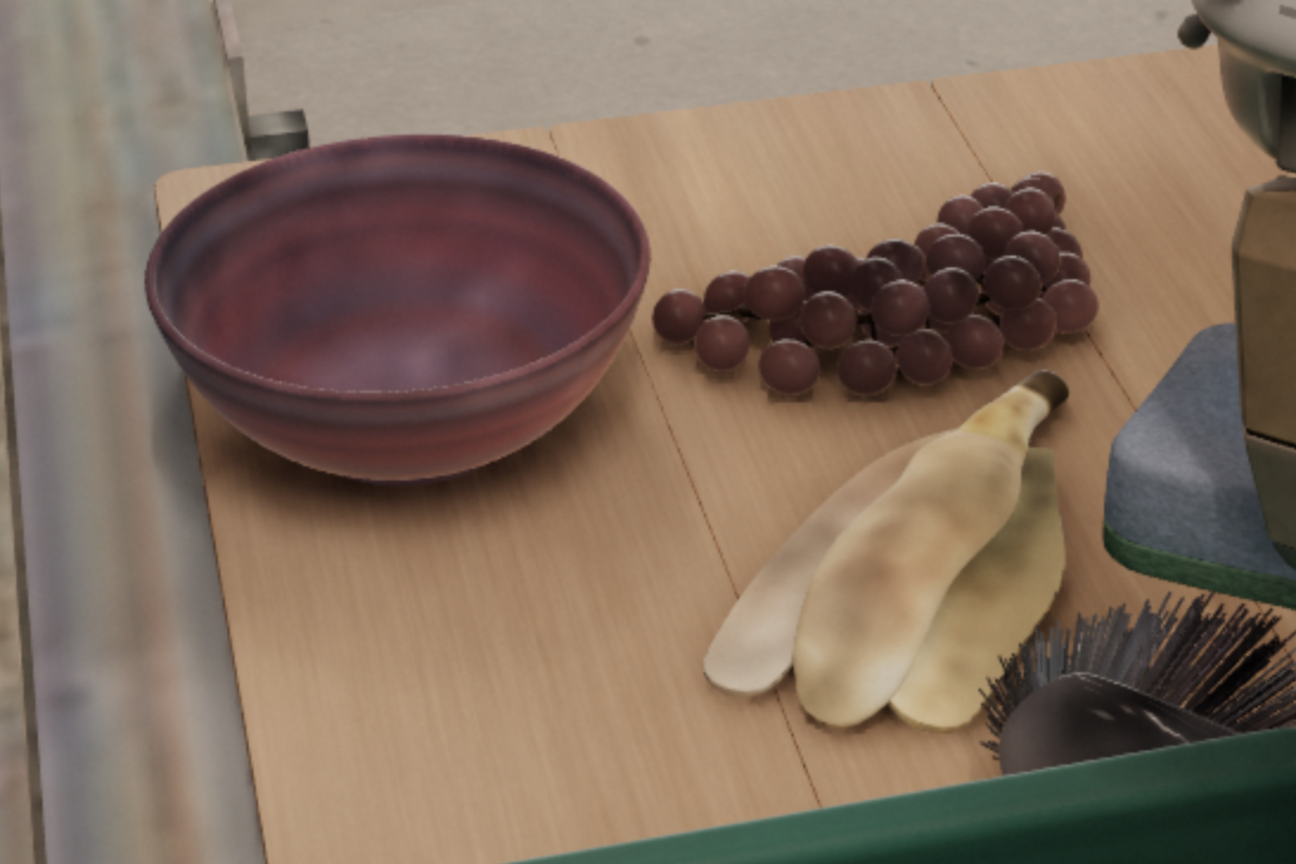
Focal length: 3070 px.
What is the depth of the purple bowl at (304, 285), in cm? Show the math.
Physical size ~ 15.0 cm
Edges: (151, 310), (637, 310)
Size in the image = 637 - 151 = 486 px
Depth = focal length * physical size / size in the image = 3070 * 15.0 / 486 = 94.8 cm
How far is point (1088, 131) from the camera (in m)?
1.139
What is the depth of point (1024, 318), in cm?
100.0
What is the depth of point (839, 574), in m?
0.879
